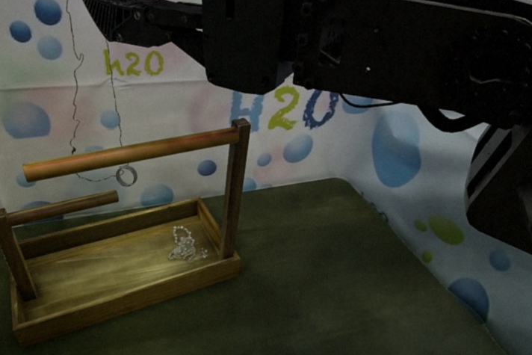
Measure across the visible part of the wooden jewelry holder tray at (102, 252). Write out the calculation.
True size ≈ 29.4 cm
Opposite edges: (6, 259), (239, 208)
Size in pixels = √((239 − 6)² + (259 − 208)²) = 239 px
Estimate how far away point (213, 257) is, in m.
0.591
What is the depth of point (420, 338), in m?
0.506
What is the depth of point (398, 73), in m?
0.153
